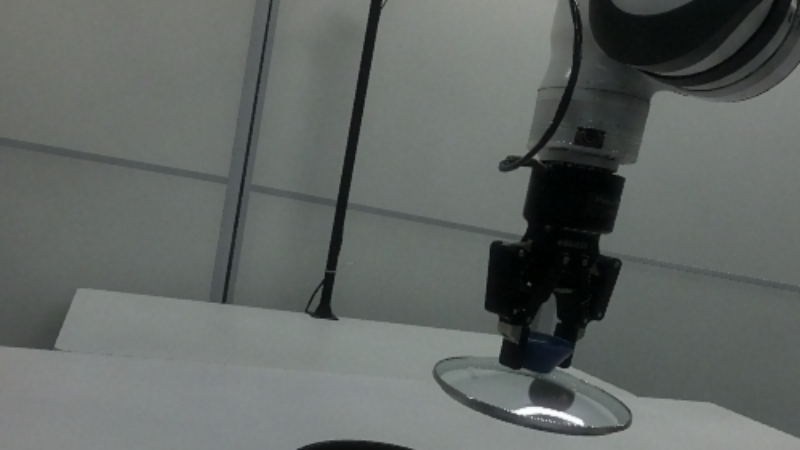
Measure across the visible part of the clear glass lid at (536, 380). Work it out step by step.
Actual span ~ 15.8 cm
Opposite edges: (448, 358), (622, 402)
Span in pixels = sqrt((622 - 448)**2 + (402 - 358)**2) = 179 px
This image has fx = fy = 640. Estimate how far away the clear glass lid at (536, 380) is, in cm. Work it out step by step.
Depth = focal length * actual span / span in pixels = 640 * 15.8 / 179 = 56.5 cm
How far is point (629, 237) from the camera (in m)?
1.96
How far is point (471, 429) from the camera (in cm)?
97.9
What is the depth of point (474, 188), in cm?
191.7
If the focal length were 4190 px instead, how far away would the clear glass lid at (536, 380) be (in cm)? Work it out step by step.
Depth = focal length * actual span / span in pixels = 4190 * 15.8 / 179 = 369.8 cm
